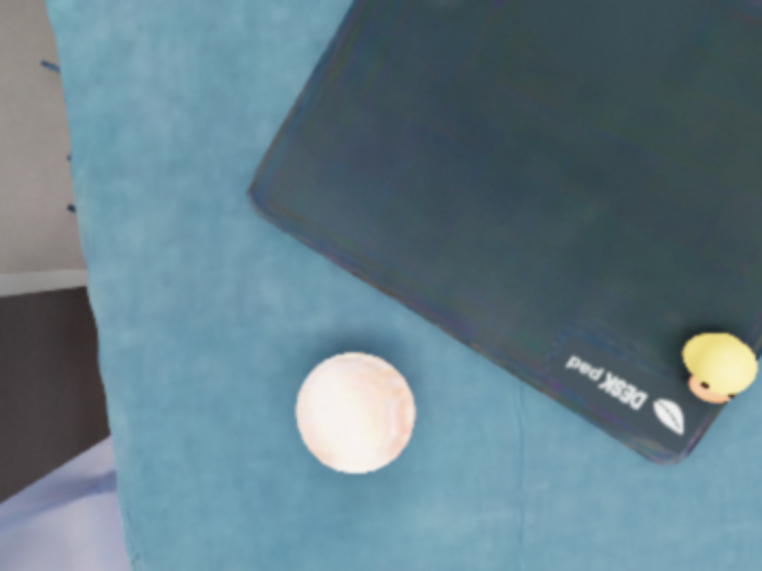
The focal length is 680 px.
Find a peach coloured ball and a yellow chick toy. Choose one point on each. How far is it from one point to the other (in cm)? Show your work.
Peach coloured ball: pixel (338, 408), depth ≈ 35.1 cm
Yellow chick toy: pixel (726, 357), depth ≈ 35.4 cm
Difference across the image ≈ 20.2 cm
Depth difference = 35.4 − 35.1 = 0.3 cm
Distance = √(difference across the image² + depth difference²) = √(20.2² + 0.3²) = 20.2 cm
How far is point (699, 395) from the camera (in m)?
0.37
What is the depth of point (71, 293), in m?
0.55
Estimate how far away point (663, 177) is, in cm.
37.6
